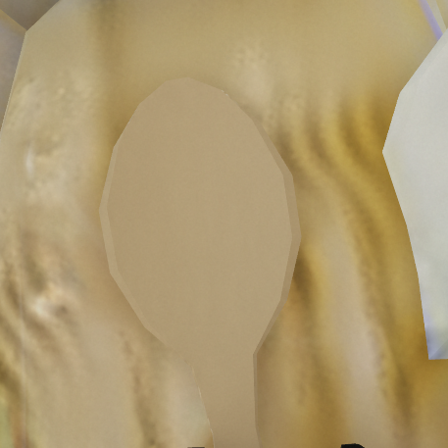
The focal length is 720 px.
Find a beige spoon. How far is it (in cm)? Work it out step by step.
Pixel: (205, 272)
Opposite edges: (105, 244), (291, 279)
Span in the image = √((291 − 105)² + (279 − 244)²) = 189 px
Real span ≈ 2.9 cm
Depth = focal length × real span ÷ span in the image = 720 × 2.9 ÷ 189 = 11.0 cm
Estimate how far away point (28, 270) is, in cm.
11.5
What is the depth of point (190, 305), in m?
0.109
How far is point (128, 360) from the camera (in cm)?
11.2
